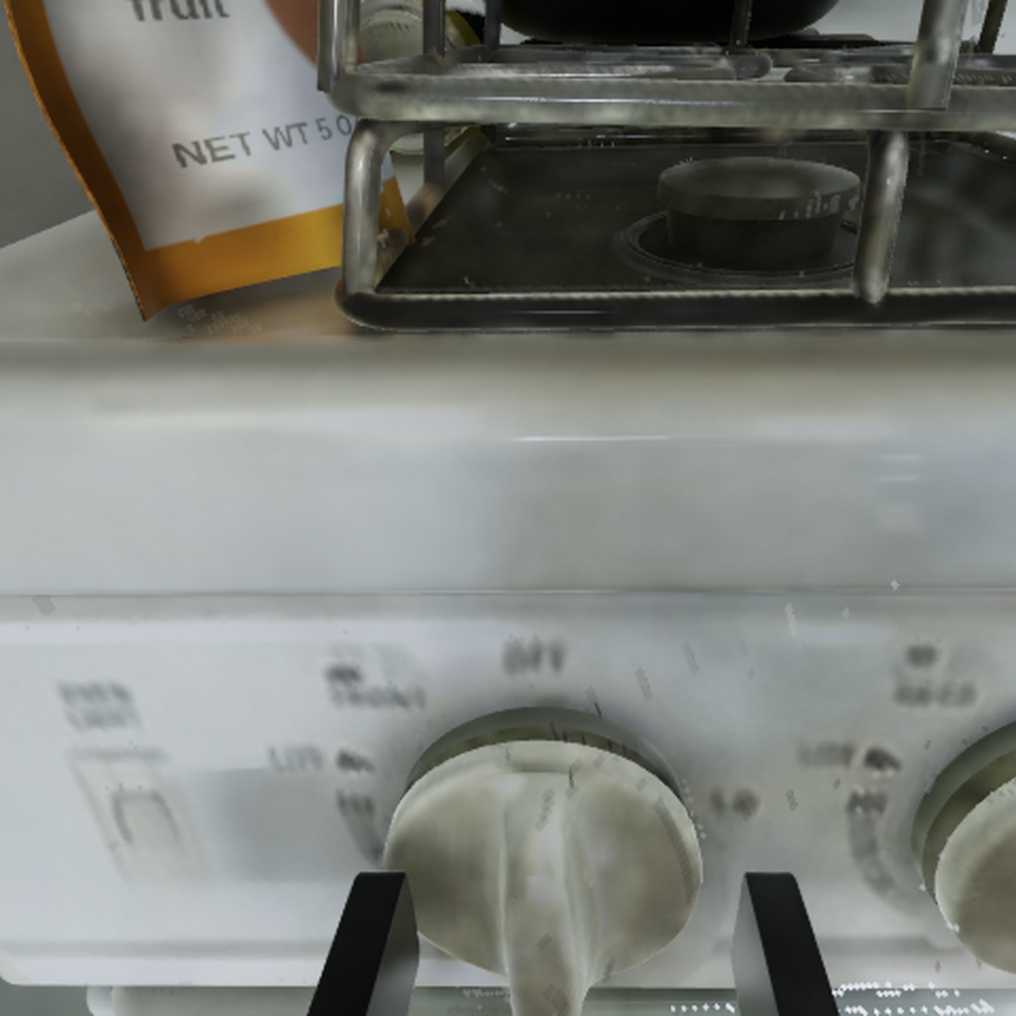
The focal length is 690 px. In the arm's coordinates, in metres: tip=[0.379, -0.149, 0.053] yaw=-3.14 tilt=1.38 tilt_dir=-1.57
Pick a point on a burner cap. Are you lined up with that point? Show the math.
Burner cap: pixel (712, 187)
Where the gripper would land if lowered vertically: (578, 970)
Error right in the image ≈ 0.040 m
Error up in the image ≈ 0.167 m
Image right, in the arm's axes = (cos(yaw), sin(yaw)) = (cos(-3.14), sin(-3.14)) = (-1.000, -0.002)
Image up, in the arm's axes = (-sin(yaw), cos(yaw)) = (0.002, -1.000)
Move = error right × image right + error up × image up = 0.040 × (-1.000, -0.002) + 0.167 × (0.002, -1.000) = (-0.040, -0.167) m
Goal = tip + move = (0.379, -0.149) + (-0.040, -0.167) = (0.339, -0.316) m
Distance to move = √((-0.040)² + (-0.167)²) = 0.172 m
Lined up (within 0.02 m)? 0.172 ≥ 0.02, so no
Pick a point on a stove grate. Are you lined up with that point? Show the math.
Stove grate: pixel (525, 102)
Where the gripper would land if lowered vertically: (578, 970)
Error right in the image ≈ -0.007 m
Error up in the image ≈ 0.084 m
Image right, in the arm's axes = (cos(yaw), sin(yaw)) = (cos(-3.14), sin(-3.14)) = (-1.000, -0.002)
Image up, in the arm's axes = (-sin(yaw), cos(yaw)) = (0.002, -1.000)
Move = error right × image right + error up × image up = -0.007 × (-1.000, -0.002) + 0.084 × (0.002, -1.000) = (0.007, -0.084) m
Goal = tip + move = (0.379, -0.149) + (0.007, -0.084) = (0.386, -0.233) m
Distance to move = √(0.007² + (-0.084)²) = 0.084 m
Lined up (within 0.02 m)? 0.084 ≥ 0.02, so no
